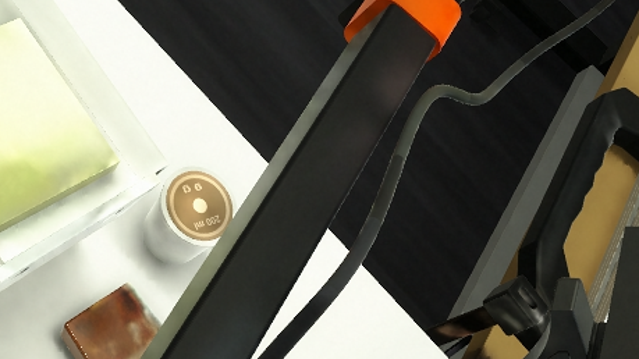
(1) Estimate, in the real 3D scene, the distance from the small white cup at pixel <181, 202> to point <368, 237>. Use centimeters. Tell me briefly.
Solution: 37.6 centimetres
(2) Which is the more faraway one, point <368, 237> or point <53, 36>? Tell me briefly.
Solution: It would be point <53, 36>.
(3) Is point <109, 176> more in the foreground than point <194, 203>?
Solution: yes
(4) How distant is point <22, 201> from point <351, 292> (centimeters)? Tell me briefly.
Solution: Roughly 28.9 centimetres.
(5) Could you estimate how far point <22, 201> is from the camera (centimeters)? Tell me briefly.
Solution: Point <22, 201> sits about 45.3 centimetres away.
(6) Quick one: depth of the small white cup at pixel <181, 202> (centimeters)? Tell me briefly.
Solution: The camera is 60.7 centimetres from the small white cup at pixel <181, 202>.
